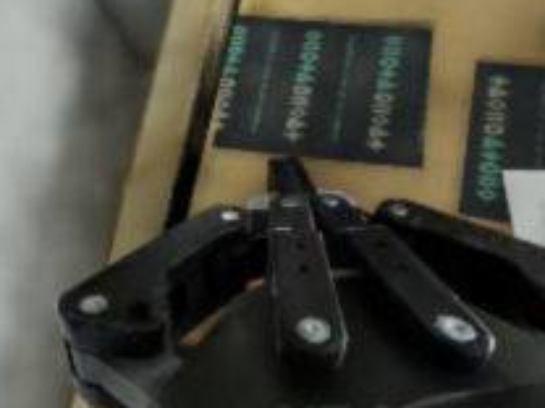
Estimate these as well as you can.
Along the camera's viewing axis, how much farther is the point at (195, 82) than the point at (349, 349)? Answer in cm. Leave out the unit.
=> 20.4
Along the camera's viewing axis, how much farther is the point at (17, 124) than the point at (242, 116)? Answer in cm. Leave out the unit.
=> 13.0
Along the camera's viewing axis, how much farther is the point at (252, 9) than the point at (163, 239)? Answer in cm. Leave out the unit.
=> 9.9
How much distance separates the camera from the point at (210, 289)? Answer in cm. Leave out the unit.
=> 12.4
